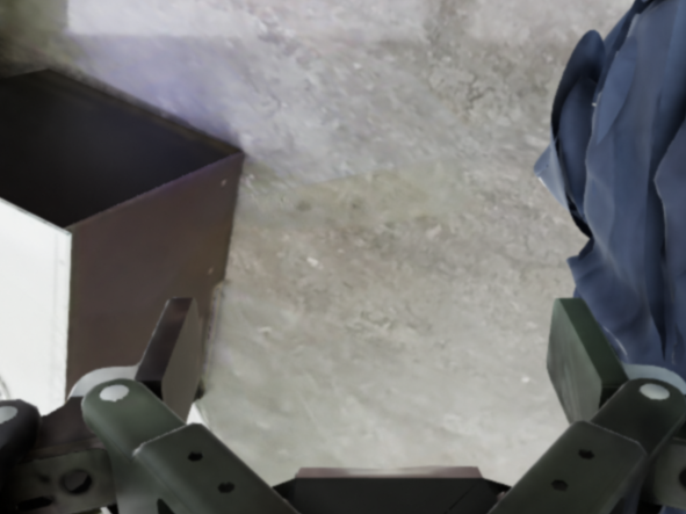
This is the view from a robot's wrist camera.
Estimate how far from the lens the surface at 399,137 is. Report lengths in feet. Leave out the unit. Answer: 4.1
depth from camera for the surface at 352,221
Report lengths in feet. Leave out the unit. Answer: 4.5
Which has the larger depth value, the surface at 474,434 or the surface at 683,275? Answer: surface at 474,434
How far do you reckon the surface at 399,137 is from the surface at 277,43? Report lengths in feet. Leave out the unit. Answer: 0.9
